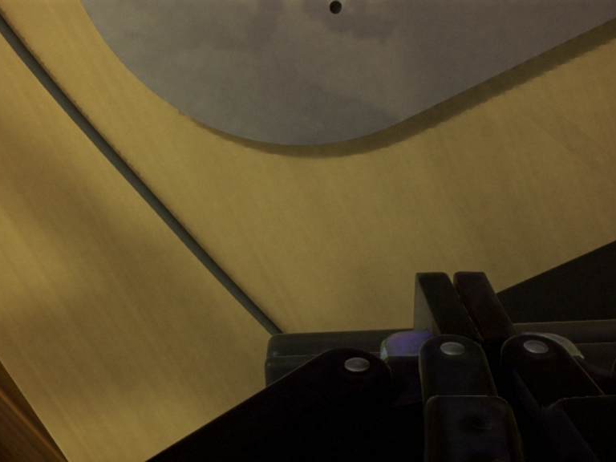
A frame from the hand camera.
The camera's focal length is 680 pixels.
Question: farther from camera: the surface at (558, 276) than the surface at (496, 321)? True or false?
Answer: true

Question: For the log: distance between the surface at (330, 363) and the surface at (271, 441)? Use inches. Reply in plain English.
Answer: The surface at (271, 441) lies at a distance from the surface at (330, 363) of about 0.9 inches.

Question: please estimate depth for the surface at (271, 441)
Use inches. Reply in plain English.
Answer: The scene depth at the surface at (271, 441) is 3.9 inches.

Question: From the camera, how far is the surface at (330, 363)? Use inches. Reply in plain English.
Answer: The camera sees the surface at (330, 363) at a depth of 4.7 inches.

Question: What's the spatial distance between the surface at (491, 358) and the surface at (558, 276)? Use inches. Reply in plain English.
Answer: From the surface at (491, 358) to the surface at (558, 276) it is 7.2 inches.

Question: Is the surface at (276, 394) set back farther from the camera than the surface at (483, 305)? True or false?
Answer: false

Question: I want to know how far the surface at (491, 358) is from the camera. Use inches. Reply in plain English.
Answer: Along the camera's viewing axis, the surface at (491, 358) is 5.3 inches out.

